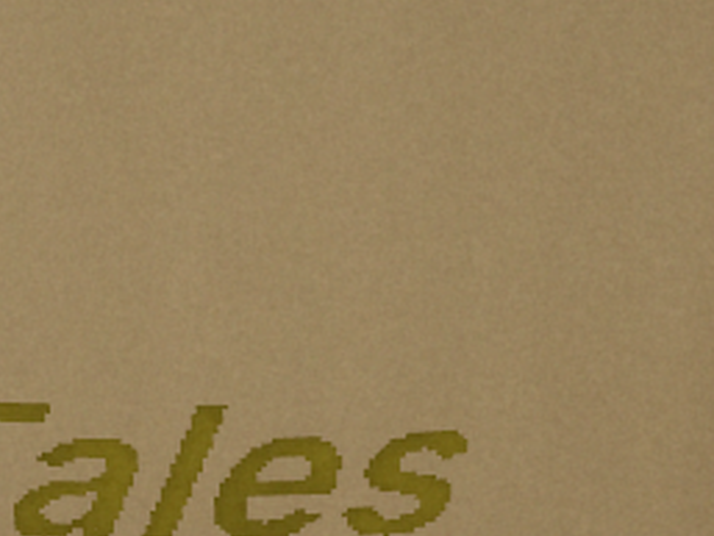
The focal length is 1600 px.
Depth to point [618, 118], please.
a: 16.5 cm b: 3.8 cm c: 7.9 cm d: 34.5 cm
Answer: b
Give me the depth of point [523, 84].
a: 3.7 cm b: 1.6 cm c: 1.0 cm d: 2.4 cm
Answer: a
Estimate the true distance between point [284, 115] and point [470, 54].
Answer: 0.4 cm
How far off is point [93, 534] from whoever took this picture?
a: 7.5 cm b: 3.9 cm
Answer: b
